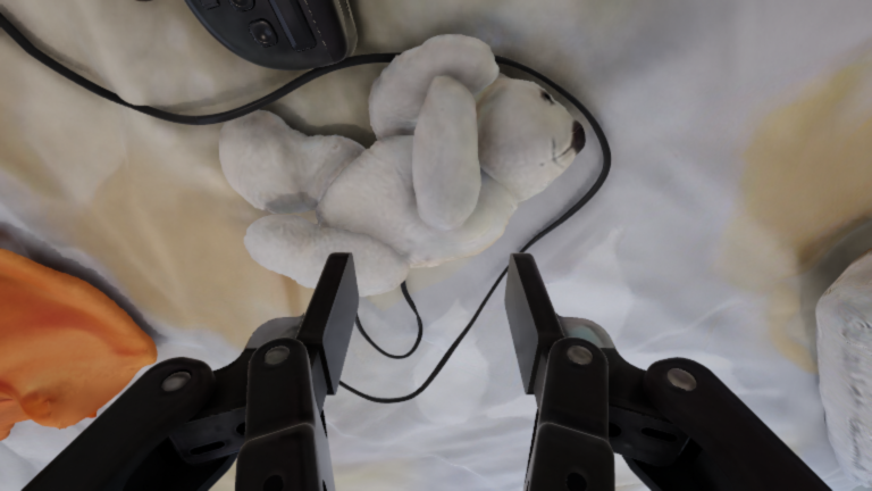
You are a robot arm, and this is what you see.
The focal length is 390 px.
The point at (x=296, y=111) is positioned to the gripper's left.
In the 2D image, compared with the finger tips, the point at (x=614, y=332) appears lower.
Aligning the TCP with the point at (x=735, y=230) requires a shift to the right.
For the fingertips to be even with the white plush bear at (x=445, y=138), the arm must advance 56 millimetres.
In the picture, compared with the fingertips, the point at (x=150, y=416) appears lower.
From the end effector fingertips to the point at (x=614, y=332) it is 326 millimetres.
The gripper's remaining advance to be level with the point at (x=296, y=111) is 133 millimetres.
